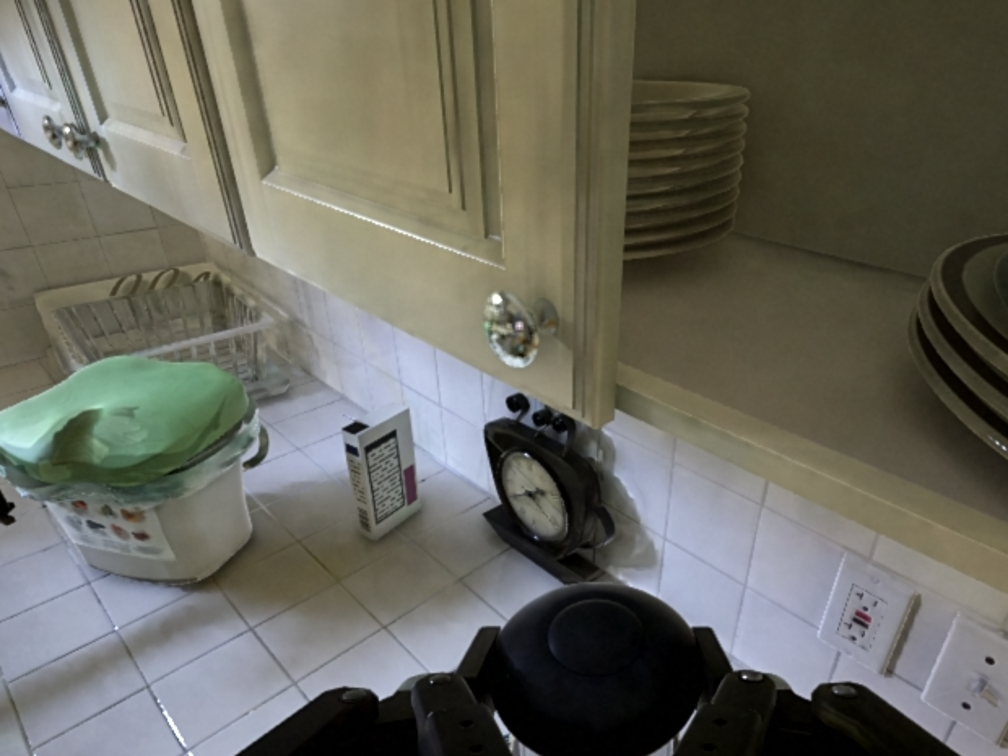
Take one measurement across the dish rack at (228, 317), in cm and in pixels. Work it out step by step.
Actual size ≈ 45.4 cm
Opposite edges: (40, 314), (274, 324)
Apparent size = √((274 - 40)² + (324 - 314)²) = 234 px
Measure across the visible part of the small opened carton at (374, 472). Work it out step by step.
Actual size ≈ 9.6 cm
Opposite edges: (349, 477), (415, 465)
Apparent size = √((415 - 349)² + (477 - 465)²) = 67 px
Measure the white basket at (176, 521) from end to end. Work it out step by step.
Actual size ≈ 31.3 cm
Opposite edges: (89, 365), (202, 578)
Apparent size = √((202 - 89)² + (578 - 365)²) = 241 px
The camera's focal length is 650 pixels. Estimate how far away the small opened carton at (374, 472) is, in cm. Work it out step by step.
Depth = focal length · actual size / apparent size = 650 · 9.6 / 67 = 93.1 cm
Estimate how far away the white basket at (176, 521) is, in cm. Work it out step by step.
Depth = focal length · actual size / apparent size = 650 · 31.3 / 241 = 84.4 cm
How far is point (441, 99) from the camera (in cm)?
29.2
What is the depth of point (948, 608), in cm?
55.8
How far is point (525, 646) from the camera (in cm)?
17.0
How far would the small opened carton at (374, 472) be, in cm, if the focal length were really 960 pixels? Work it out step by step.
Depth = focal length · actual size / apparent size = 960 · 9.6 / 67 = 137.6 cm
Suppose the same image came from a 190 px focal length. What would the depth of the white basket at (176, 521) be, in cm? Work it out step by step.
Depth = focal length · actual size / apparent size = 190 · 31.3 / 241 = 24.7 cm
